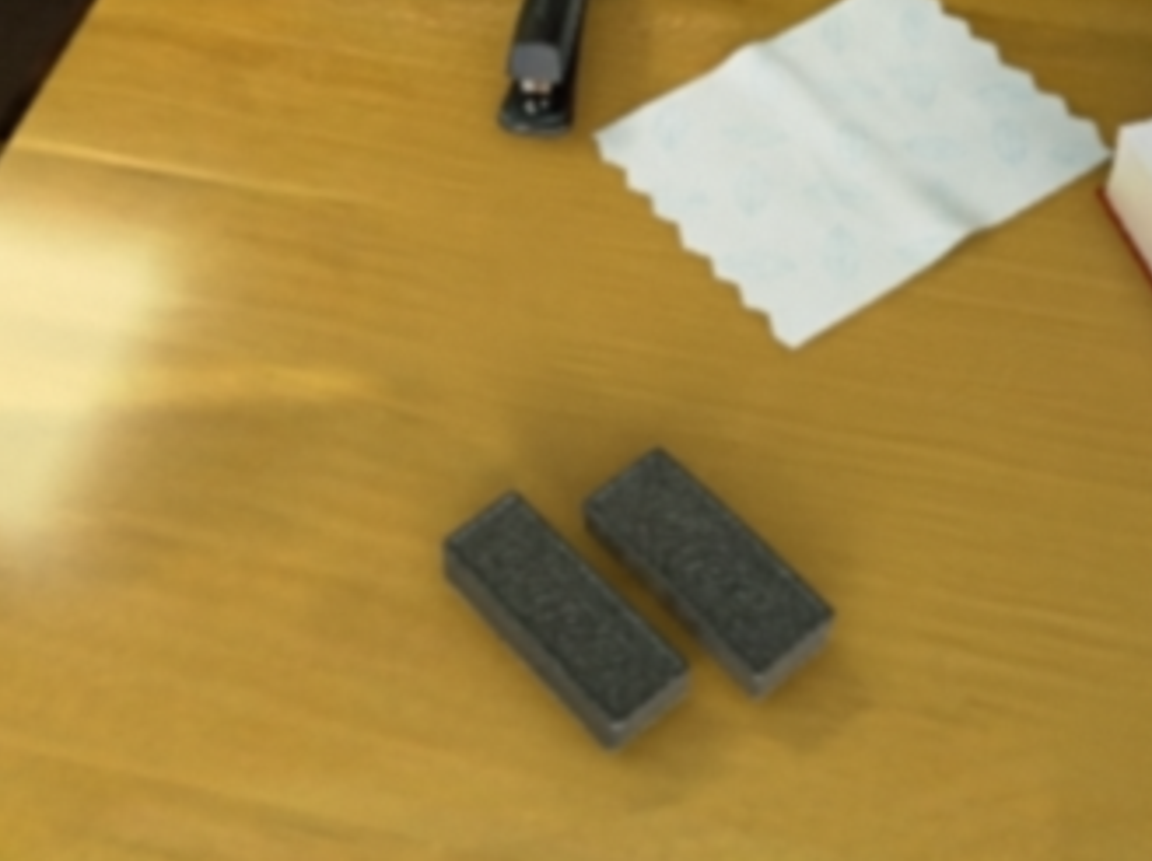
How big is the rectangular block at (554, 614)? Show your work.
Actual size ≈ 12.7 cm
Edges: (465, 525), (657, 717)
Size in pixels = √((657 - 465)² + (717 - 525)²) = 272 px
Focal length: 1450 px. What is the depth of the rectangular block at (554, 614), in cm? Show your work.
Depth = focal length · actual size / size in pixels = 1450 · 12.7 / 272 = 67.7 cm
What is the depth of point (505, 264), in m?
0.814
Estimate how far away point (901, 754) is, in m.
0.651
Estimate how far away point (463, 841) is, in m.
0.638
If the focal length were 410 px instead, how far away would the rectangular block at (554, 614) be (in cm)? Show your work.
Depth = focal length · actual size / size in pixels = 410 · 12.7 / 272 = 19.1 cm
